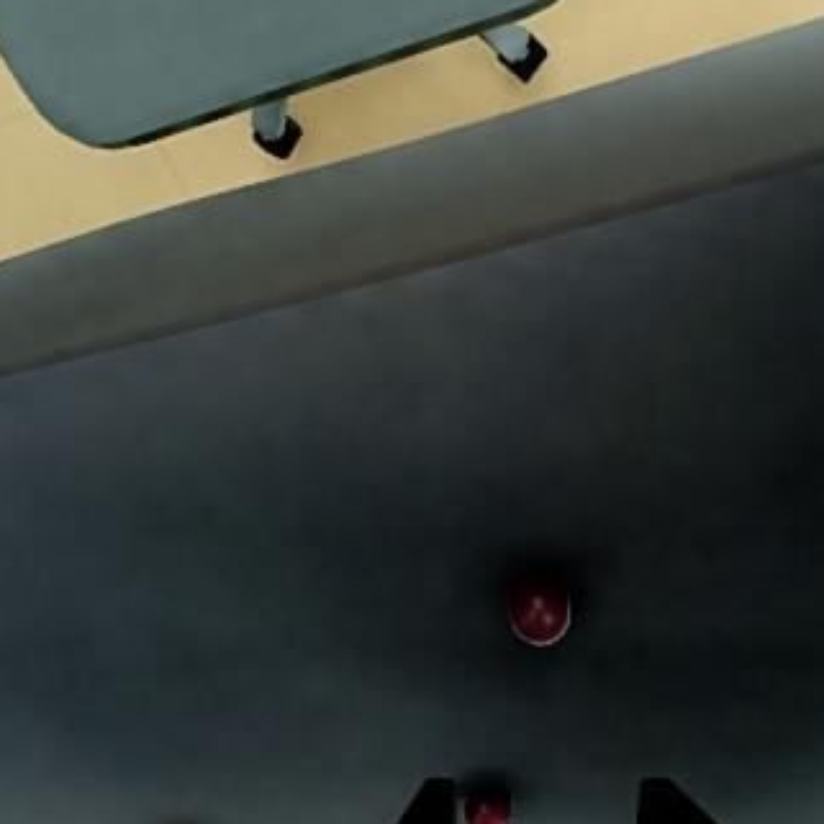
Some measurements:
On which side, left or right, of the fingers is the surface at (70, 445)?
Left.
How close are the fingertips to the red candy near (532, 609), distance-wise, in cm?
3.3 centimetres.
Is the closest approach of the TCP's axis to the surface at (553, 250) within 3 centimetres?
No.
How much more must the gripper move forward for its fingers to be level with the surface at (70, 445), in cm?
3.1 centimetres.
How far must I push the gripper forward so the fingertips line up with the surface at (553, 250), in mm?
20 millimetres.
